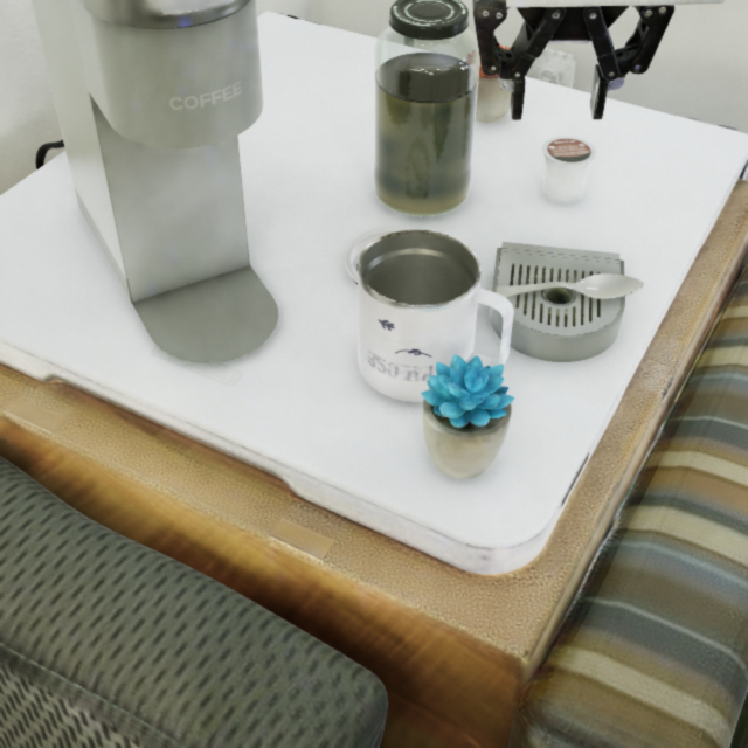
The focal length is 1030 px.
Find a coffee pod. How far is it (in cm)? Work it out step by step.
Position in the image: (567, 188)
Edge pixels: (569, 137), (569, 203)
Size in pixels = 203 - 137 = 66 px
Actual size ≈ 6.1 cm
Depth = focal length × actual size / size in pixels = 1030 × 6.1 / 66 = 95.2 cm
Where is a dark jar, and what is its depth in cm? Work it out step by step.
Position in the image: (408, 124)
Edge pixels: (422, 216), (427, 39)
Size in pixels = √((427 - 422)² + (216 - 39)²) = 177 px
Actual size ≈ 16.1 cm
Depth = focal length × actual size / size in pixels = 1030 × 16.1 / 177 = 93.7 cm
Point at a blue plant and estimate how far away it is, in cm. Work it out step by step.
Position in the image: (466, 450)
Edge pixels: (467, 362), (467, 478)
Size in pixels = 478 - 362 = 116 px
Actual size ≈ 8.1 cm
Depth = focal length × actual size / size in pixels = 1030 × 8.1 / 116 = 71.9 cm
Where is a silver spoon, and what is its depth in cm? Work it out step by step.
Position in the image: (622, 284)
Edge pixels: (513, 286), (642, 286)
Size in pixels = 642 - 513 = 129 px
Actual size ≈ 10.3 cm
Depth = focal length × actual size / size in pixels = 1030 × 10.3 / 129 = 82.2 cm
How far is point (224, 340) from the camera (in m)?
0.822
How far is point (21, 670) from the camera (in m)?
0.696
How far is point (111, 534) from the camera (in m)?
0.764
